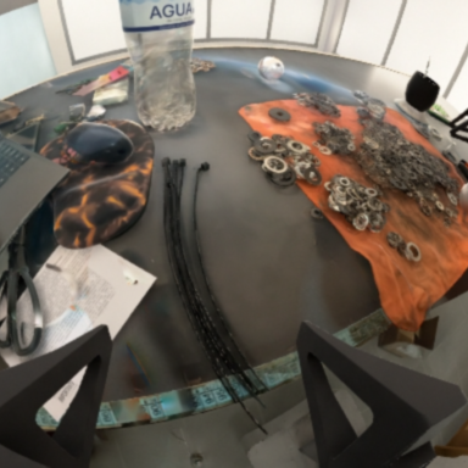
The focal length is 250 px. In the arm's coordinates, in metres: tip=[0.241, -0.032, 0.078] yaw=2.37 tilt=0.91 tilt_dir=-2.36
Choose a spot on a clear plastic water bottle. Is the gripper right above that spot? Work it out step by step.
Clear plastic water bottle: pixel (160, 74)
Where the gripper would land: (202, 350)
Error right in the picture ≈ -0.052 m
Error up in the picture ≈ 0.262 m
Picture right, in the arm's axes = (cos(yaw), sin(yaw)) = (cos(2.37), sin(2.37)) = (-0.717, 0.697)
Picture up, in the arm's axes = (-sin(yaw), cos(yaw)) = (-0.697, -0.717)
Move = error right * picture right + error up * picture up = -0.052 * (-0.717, 0.697) + 0.262 * (-0.697, -0.717) = (-0.145, -0.224) m
Target = tip + move = (0.241, -0.032) + (-0.145, -0.224) = (0.096, -0.256) m
Distance to move = sqrt((-0.145)^2 + (-0.224)^2) = 0.267 m
Lined up (within 0.02 m)? 0.267 >= 0.02, so no
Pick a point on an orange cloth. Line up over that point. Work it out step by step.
Orange cloth: pixel (449, 251)
Where the gripper would land: (202, 350)
Error right in the picture ≈ 0.324 m
Error up in the picture ≈ 0.080 m
Picture right, in the arm's axes = (cos(yaw), sin(yaw)) = (cos(2.37), sin(2.37)) = (-0.717, 0.697)
Picture up, in the arm's axes = (-sin(yaw), cos(yaw)) = (-0.697, -0.717)
Move = error right * picture right + error up * picture up = 0.324 * (-0.717, 0.697) + 0.080 * (-0.697, -0.717) = (-0.288, 0.168) m
Target = tip + move = (0.241, -0.032) + (-0.288, 0.168) = (-0.047, 0.136) m
Distance to move = sqrt((-0.288)^2 + 0.168^2) = 0.333 m
Lined up already (within 0.02 m)? 0.333 >= 0.02, so no
